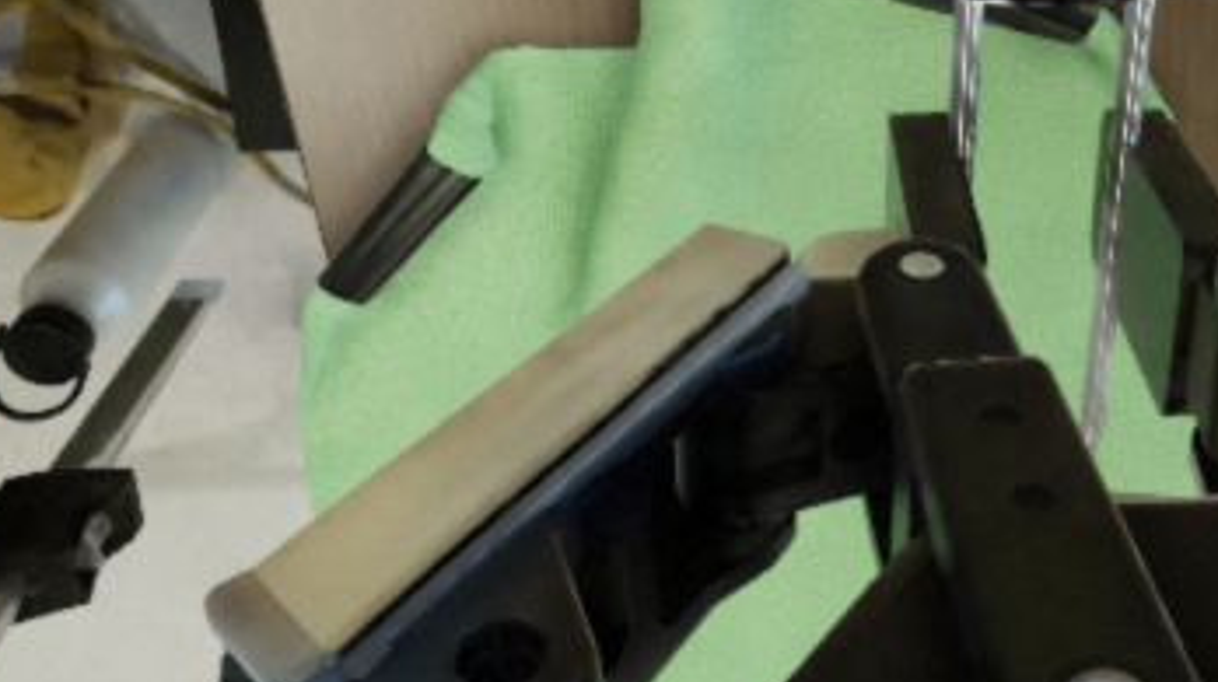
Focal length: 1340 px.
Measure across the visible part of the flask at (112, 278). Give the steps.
Actual size ~ 7.3 cm
Edges: (56, 235), (146, 304)
Size in pixels = sqrt((146 - 56)**2 + (304 - 235)**2) = 113 px
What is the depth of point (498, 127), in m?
0.329
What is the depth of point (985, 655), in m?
0.078
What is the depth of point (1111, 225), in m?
0.160
